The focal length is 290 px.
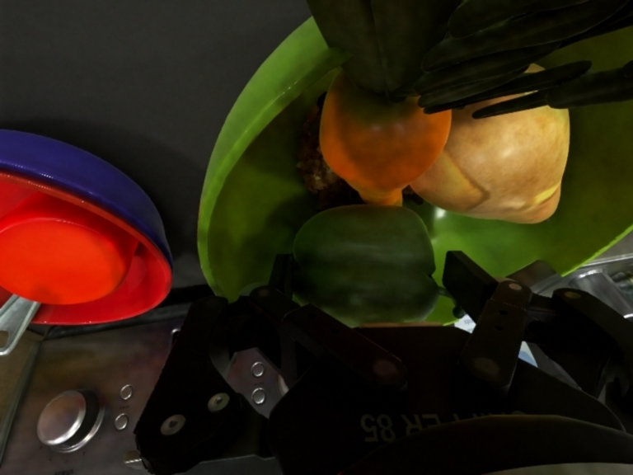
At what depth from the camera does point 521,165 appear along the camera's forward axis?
109mm

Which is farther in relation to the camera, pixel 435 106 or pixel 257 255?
pixel 257 255

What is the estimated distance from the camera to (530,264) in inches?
6.80

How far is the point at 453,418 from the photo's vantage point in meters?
0.068

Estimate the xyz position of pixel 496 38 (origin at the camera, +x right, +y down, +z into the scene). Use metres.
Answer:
(0.023, -0.025, 0.037)

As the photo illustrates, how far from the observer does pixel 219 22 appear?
0.126m

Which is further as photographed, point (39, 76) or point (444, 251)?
point (444, 251)

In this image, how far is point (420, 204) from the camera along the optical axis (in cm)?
20.4

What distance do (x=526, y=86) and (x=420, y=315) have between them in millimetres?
116

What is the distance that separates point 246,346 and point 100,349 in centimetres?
20.0

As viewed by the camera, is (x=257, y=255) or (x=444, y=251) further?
(x=444, y=251)

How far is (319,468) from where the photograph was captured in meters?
0.058

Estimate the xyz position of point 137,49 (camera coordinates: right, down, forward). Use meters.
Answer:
(-0.079, -0.083, 0.129)

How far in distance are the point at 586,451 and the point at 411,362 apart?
49 mm

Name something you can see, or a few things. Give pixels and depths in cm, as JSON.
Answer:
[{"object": "bowl", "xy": [54, 157], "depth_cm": 13.2}]

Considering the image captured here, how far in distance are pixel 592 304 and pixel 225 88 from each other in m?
0.181

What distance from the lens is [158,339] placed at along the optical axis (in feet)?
0.781

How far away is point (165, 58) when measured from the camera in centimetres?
13.3
